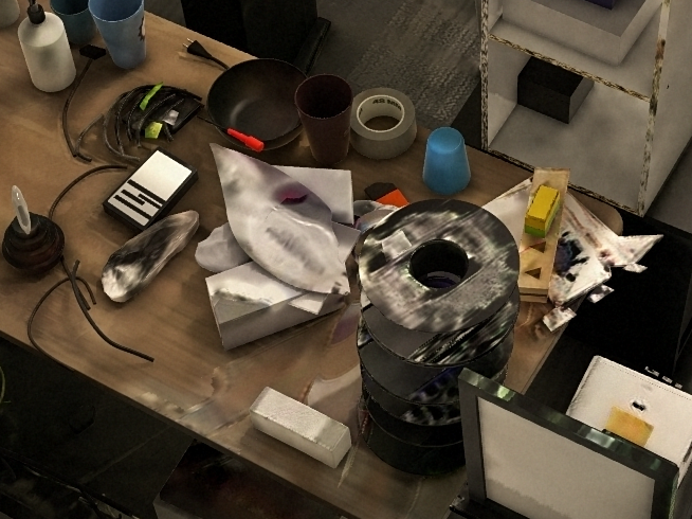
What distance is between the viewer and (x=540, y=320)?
258.2 cm

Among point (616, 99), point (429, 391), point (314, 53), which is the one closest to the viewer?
point (429, 391)

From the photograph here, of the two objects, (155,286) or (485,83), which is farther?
(485,83)

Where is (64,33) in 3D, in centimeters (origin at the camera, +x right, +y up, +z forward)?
(-45.2, 36.2, 282.0)

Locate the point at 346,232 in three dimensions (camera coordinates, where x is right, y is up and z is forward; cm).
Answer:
(0.1, 4.0, 259.2)

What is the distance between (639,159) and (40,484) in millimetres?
1256

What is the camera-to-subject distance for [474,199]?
8.907ft

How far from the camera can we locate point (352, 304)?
8.593ft

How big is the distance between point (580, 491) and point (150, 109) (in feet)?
3.651

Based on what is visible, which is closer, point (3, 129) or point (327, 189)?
point (327, 189)

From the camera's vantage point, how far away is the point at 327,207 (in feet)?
8.647

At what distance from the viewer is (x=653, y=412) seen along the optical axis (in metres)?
2.870

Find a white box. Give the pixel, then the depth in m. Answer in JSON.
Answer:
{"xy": [258, 302], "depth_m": 2.543}

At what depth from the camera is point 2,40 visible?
9.726 ft

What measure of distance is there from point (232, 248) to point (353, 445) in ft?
1.160

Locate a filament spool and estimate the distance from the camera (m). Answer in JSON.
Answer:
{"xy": [394, 293], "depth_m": 2.133}

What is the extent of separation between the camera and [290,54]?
378.3 cm

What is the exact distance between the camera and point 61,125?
2851 mm

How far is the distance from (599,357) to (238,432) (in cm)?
72.3

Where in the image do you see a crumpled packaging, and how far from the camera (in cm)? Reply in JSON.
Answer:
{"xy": [586, 252], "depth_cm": 263.6}

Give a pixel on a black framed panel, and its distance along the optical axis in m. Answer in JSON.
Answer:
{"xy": [581, 503], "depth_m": 2.050}
